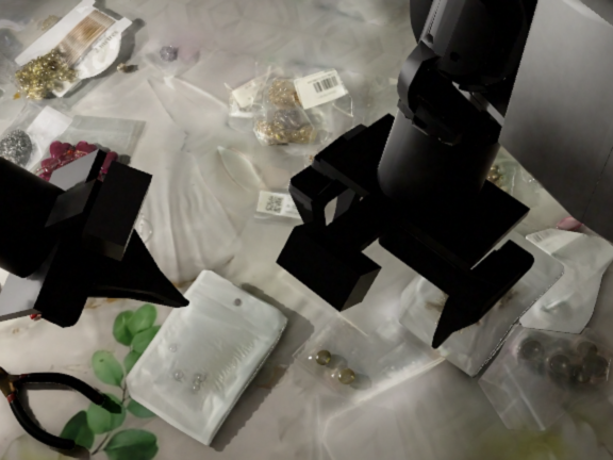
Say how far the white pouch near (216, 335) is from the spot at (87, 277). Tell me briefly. It's about 142 millimeters.
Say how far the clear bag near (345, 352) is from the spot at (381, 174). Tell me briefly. It's about 180 millimeters.
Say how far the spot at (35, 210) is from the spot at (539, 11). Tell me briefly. It's about 296 millimeters.
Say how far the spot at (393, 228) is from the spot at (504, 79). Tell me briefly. It's about 117 millimeters.
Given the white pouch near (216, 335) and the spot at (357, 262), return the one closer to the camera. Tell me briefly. The spot at (357, 262) is closer.
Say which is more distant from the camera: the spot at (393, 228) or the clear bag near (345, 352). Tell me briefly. Probably the clear bag near (345, 352).
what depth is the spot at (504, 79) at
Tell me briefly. 422 millimeters.
